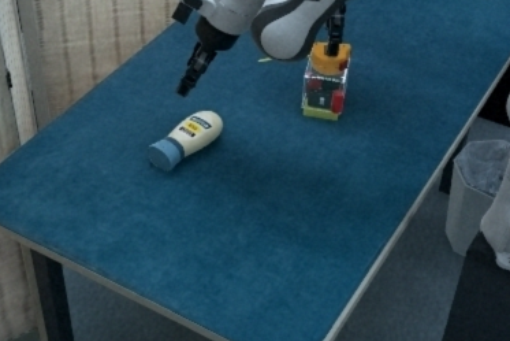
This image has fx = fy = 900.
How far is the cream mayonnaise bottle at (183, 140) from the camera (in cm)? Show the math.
True span ≈ 16.1 cm
Edge pixels: (153, 163), (218, 115)
Span in pixels = √((218 - 153)² + (163 - 115)²) = 81 px
Depth = focal length · true span / span in pixels = 900 · 16.1 / 81 = 178.9 cm
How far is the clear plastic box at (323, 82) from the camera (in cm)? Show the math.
True span ≈ 8.5 cm
Edge pixels: (303, 80), (346, 86)
Span in pixels = √((346 - 303)² + (86 - 80)²) = 43 px
Depth = focal length · true span / span in pixels = 900 · 8.5 / 43 = 177.9 cm
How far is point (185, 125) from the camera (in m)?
1.715
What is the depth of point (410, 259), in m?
2.523
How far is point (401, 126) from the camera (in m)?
1.823
